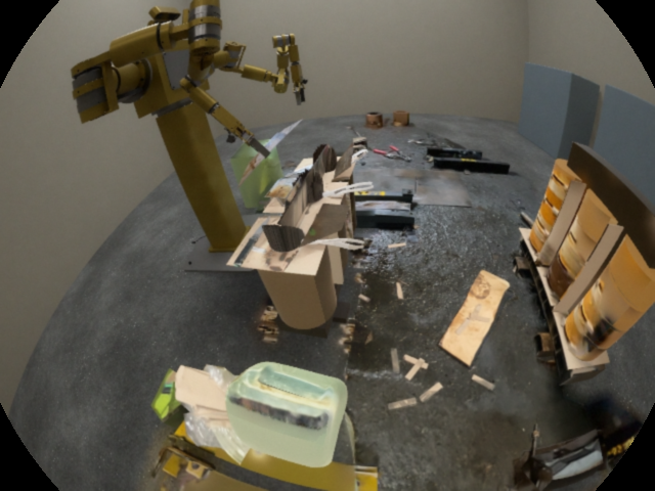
Point (185,184) sits 954 mm from the camera.
In this photo, of point (171,45) and point (163,65), the one closer to the camera is point (171,45).
Going straight from point (171,45) to point (594,232) covers 1186 mm.
Seen from the camera, point (320,386) lies at a depth of 417 mm.
Between point (320,386) and point (185,184), the distance is 969 mm.
Point (244,449) is at a depth of 399 mm.
Measured from the camera, point (594,232) is 417 mm away.
